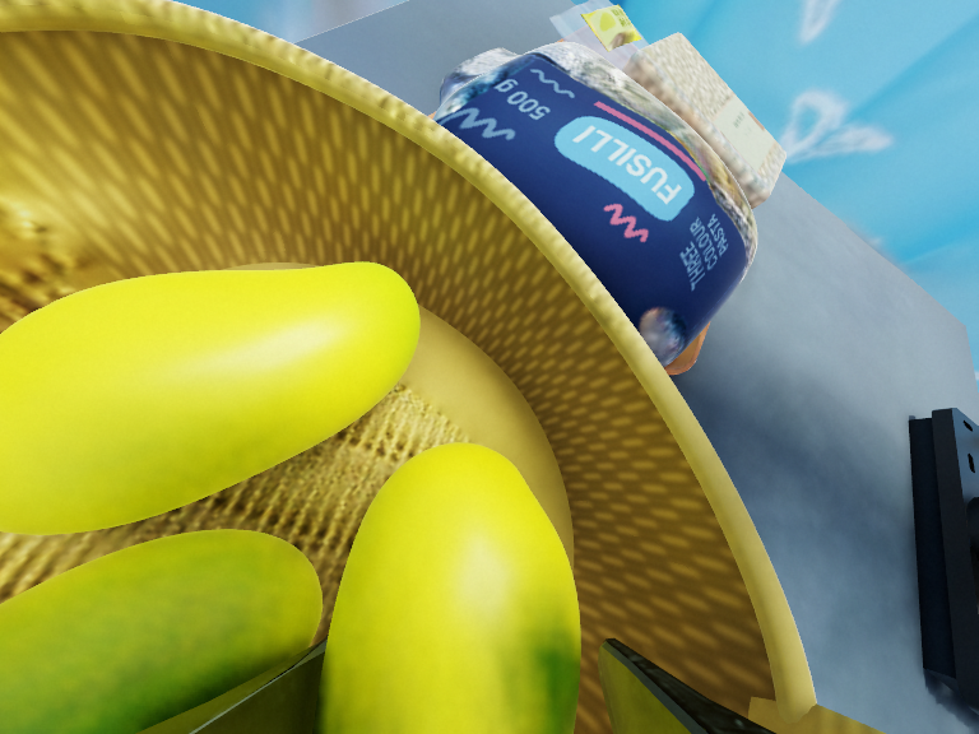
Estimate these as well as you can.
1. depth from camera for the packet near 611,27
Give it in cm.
24.2 cm
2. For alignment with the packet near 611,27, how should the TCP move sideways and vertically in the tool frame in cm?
9.9 cm to the right and 28.7 cm up
